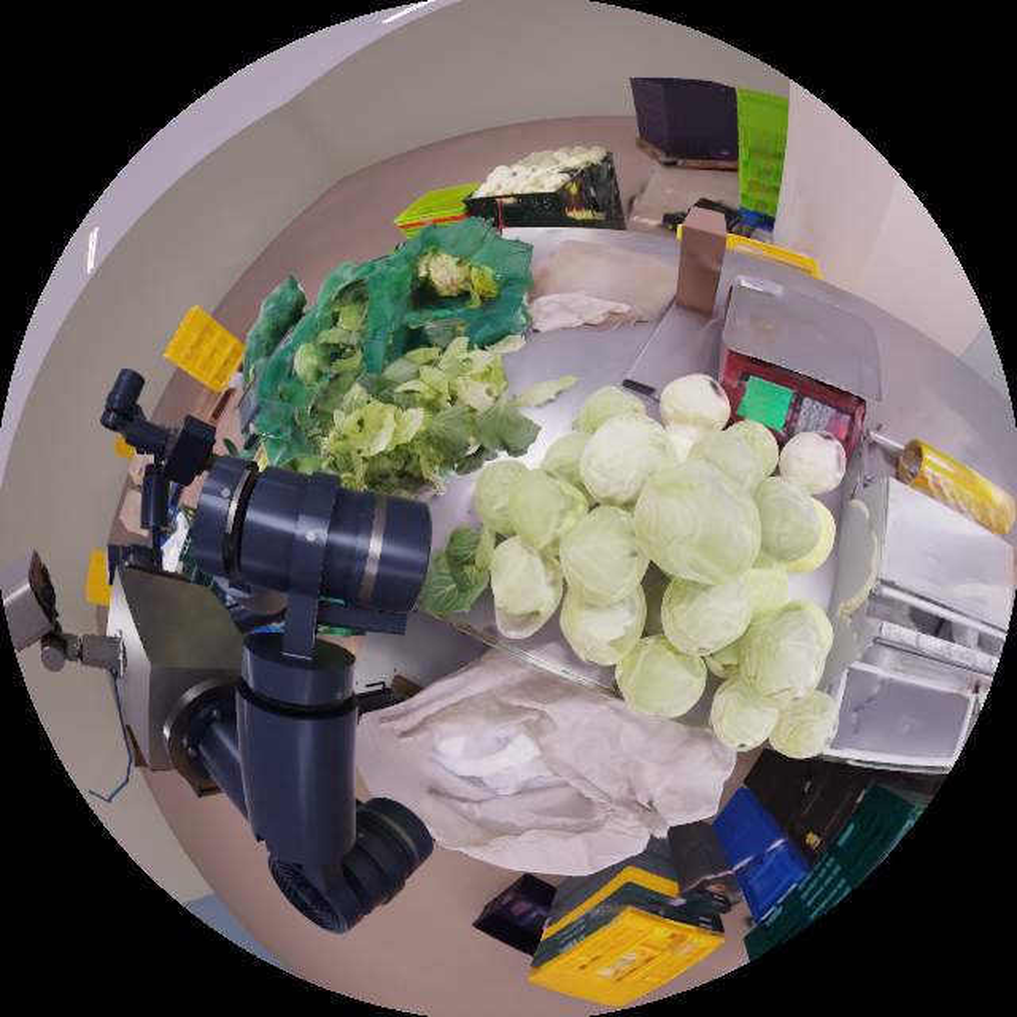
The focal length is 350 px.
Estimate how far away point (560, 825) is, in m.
0.46
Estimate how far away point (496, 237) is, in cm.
73.7
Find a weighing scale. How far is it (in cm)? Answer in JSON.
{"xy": [831, 329], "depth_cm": 42.0}
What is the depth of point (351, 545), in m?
0.17
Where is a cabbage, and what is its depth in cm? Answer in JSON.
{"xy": [590, 552], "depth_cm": 39.1}
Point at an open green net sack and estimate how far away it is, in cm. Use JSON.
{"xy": [404, 310], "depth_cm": 79.8}
